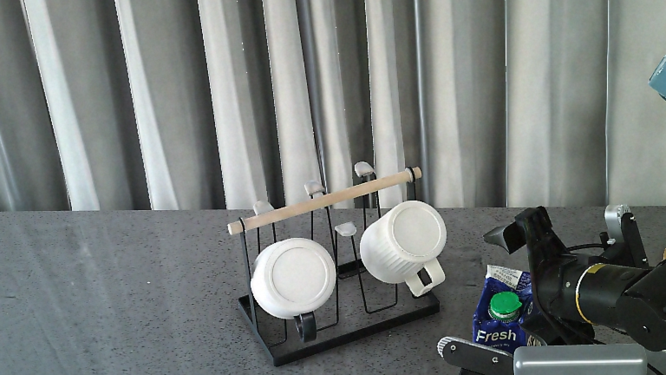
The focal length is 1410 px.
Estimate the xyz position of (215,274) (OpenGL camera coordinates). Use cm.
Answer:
(-15.5, -11.5, -186.1)

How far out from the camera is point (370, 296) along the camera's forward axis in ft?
5.913

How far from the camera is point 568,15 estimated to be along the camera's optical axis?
1.799 meters

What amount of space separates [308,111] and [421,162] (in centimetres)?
22.5

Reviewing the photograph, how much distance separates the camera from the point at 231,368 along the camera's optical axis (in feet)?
5.604

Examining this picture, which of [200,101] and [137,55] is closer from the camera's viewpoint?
[137,55]

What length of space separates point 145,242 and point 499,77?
537 mm

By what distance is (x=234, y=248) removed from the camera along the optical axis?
6.249ft

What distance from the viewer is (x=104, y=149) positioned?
200.1 cm

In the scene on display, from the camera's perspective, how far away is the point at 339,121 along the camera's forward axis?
1.866 meters

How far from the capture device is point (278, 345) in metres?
1.737

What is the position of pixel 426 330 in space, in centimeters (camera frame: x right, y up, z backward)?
(11.5, -17.6, -174.1)

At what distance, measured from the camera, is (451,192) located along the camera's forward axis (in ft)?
6.345

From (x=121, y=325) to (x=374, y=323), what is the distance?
12.59 inches

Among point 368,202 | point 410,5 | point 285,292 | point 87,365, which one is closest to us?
point 285,292

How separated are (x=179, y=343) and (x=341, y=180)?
33.7cm

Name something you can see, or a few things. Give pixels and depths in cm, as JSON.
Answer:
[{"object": "black wire cup rack", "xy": [375, 185], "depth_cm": 169.8}, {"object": "white ribbed mug", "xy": [417, 236], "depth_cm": 165.7}]
